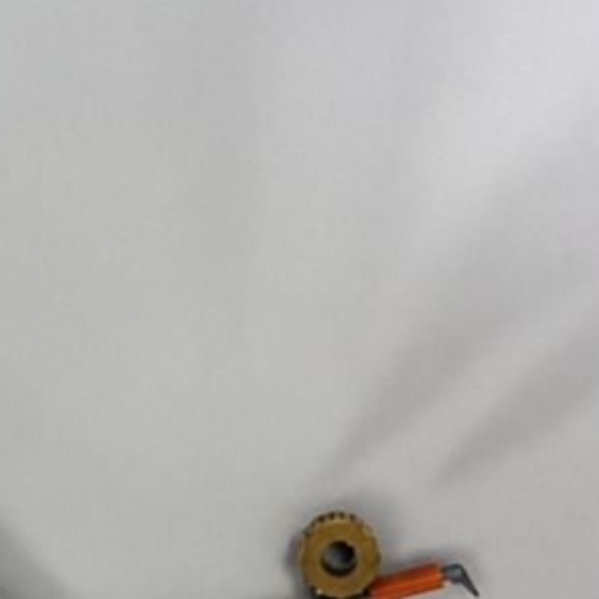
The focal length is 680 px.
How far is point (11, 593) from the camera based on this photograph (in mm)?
236

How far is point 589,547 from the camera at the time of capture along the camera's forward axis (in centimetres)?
23.7

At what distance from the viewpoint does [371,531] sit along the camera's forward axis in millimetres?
231

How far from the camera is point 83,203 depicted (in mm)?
242

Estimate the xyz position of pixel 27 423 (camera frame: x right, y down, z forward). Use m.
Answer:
(-0.100, 0.046, 0.239)

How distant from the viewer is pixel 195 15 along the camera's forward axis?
244 mm

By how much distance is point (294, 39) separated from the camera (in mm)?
244

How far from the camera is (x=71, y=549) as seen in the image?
23.7 centimetres

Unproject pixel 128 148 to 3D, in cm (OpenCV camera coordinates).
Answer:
(-6.0, -5.0, 24.3)

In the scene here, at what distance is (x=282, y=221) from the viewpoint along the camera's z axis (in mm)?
241
